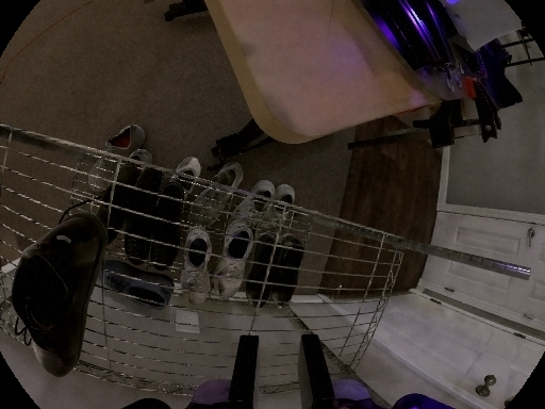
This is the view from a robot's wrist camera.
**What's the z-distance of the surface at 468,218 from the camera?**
Close to 118.1 cm.

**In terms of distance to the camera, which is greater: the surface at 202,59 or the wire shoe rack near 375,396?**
The surface at 202,59.

